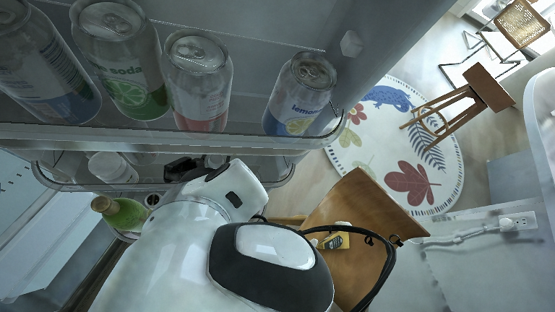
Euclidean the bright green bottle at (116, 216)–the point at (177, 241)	357 mm.
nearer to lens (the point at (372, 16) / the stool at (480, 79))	The point at (372, 16).
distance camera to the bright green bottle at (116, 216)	426 mm.
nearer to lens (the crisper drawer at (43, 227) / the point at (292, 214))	The crisper drawer at (43, 227).
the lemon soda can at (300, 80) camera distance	224 mm.
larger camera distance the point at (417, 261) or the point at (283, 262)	The point at (417, 261).
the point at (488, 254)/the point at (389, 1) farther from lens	The point at (488, 254).
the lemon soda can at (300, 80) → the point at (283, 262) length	170 mm.
